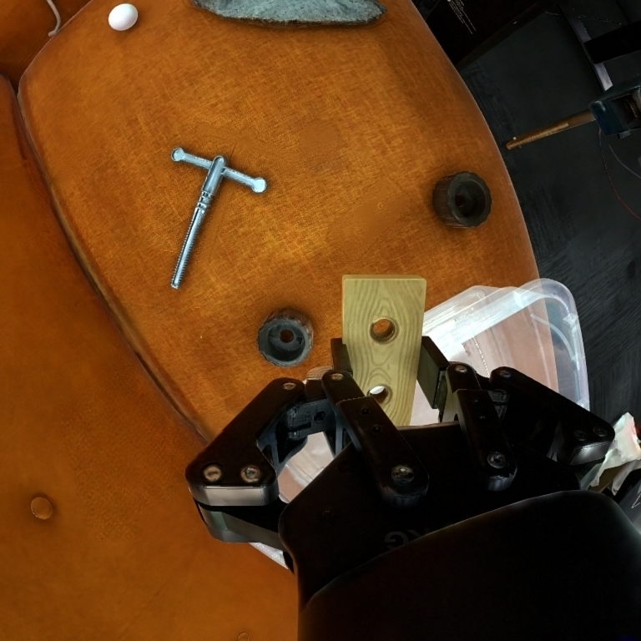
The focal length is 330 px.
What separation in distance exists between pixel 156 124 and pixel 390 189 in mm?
269

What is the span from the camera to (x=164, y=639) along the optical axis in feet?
0.754

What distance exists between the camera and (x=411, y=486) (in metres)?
0.065

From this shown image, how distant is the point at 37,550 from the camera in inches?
6.74

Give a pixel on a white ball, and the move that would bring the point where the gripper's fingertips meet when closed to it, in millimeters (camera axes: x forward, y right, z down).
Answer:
(122, 21), offset (42, -255, -357)

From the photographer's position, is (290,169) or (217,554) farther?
(217,554)

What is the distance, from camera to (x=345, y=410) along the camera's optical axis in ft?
0.310

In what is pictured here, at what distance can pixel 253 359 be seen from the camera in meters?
0.381

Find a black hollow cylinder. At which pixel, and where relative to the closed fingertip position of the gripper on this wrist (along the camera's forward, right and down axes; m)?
[445, 191], offset (0.123, 0.094, -0.146)

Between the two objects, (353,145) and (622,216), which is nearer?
(353,145)

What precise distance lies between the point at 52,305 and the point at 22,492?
0.632ft

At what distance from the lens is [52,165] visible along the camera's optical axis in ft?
0.965

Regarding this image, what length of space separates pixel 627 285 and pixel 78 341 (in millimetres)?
1537

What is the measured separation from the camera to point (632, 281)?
0.850 m

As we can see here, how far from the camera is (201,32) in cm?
24.8

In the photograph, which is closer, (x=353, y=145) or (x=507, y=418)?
(x=507, y=418)

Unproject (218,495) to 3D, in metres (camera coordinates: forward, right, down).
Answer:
(0.071, -0.025, 0.043)

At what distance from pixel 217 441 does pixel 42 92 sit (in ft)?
1.716

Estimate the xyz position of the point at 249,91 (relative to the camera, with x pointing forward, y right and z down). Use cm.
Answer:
(28.0, -7.5, -24.0)
